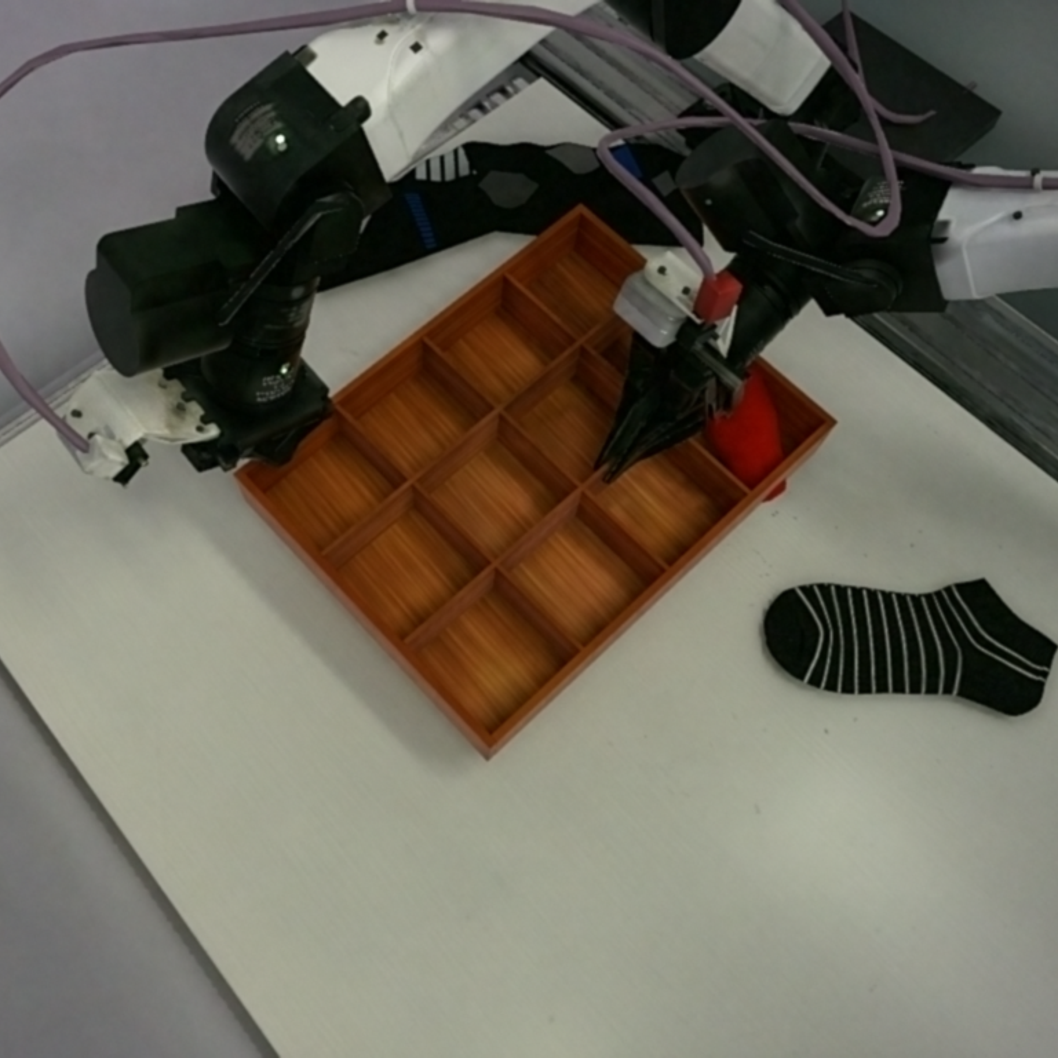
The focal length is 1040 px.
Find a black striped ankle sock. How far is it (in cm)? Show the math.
Position in the image: (930, 650)
Edges: (764, 616), (1055, 654)
Size in pixels = √((1055 - 764)² + (654 - 616)²) = 293 px
Real size ≈ 20.6 cm
Distance = focal length × real size / size in pixels = 1040 × 20.6 / 293 = 73.1 cm
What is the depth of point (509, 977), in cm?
67.9
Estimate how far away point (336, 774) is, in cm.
73.7
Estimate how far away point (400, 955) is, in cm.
68.7
